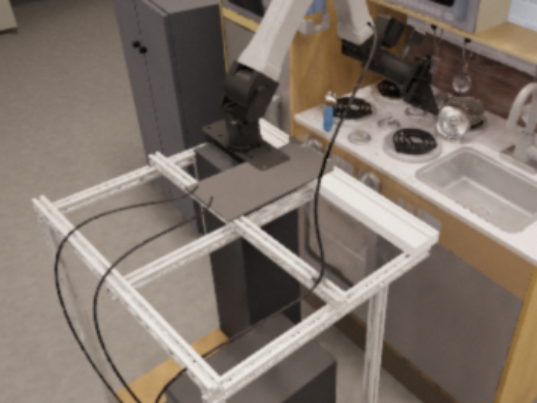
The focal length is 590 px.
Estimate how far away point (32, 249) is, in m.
1.92
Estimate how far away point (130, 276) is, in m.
0.87
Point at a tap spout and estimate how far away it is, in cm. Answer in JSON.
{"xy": [527, 93], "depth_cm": 114.5}
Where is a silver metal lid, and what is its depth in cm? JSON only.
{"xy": [456, 117], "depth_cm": 135.4}
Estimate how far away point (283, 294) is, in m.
1.33
